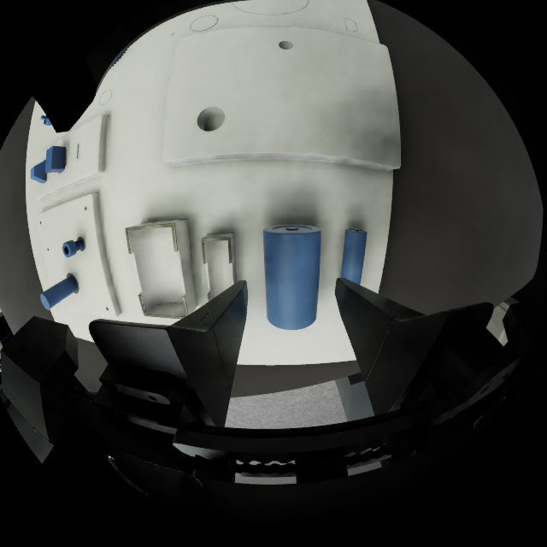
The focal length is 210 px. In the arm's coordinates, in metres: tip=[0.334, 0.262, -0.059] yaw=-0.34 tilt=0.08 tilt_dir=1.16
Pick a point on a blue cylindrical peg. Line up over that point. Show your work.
Blue cylindrical peg: pixel (67, 283)
Going straight down, the gripper lands at: (287, 269)
Error right in the picture ≈ -0.200 m
Error up in the picture ≈ 0.001 m
Picture right, in the arm's axes = (cos(yaw), sin(yaw)) = (cos(-0.34), sin(-0.34)) = (0.943, -0.333)
Picture up, in the arm's axes = (-sin(yaw), cos(yaw)) = (0.333, 0.943)
Move = error right × picture right + error up × picture up = -0.200 × (0.943, -0.333) + 0.001 × (0.333, 0.943) = (-0.188, 0.068) m
New position = tip + move = (0.334, 0.262) + (-0.188, 0.068) = (0.146, 0.330) m
Length of the move = √((-0.188)² + 0.068²) = 0.200 m
Lined up before the move (within 0.02 m)? 0.200 ≥ 0.02, so no
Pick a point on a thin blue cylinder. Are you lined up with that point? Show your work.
Thin blue cylinder: pixel (352, 255)
Going straight down, the gripper lands at: (287, 269)
Error right in the picture ≈ 0.040 m
Error up in the picture ≈ 0.013 m
Picture right, in the arm's axes = (cos(yaw), sin(yaw)) = (cos(-0.34), sin(-0.34)) = (0.943, -0.333)
Picture up, in the arm's axes = (-sin(yaw), cos(yaw)) = (0.333, 0.943)
Move = error right × picture right + error up × picture up = 0.040 × (0.943, -0.333) + 0.013 × (0.333, 0.943) = (0.042, -0.001) m
New position = tip + move = (0.334, 0.262) + (0.042, -0.001) = (0.376, 0.261) m
Length of the move = √(0.042² + (-0.001)²) = 0.042 m
Lined up (within 0.02 m)? 0.042 ≥ 0.02, so no
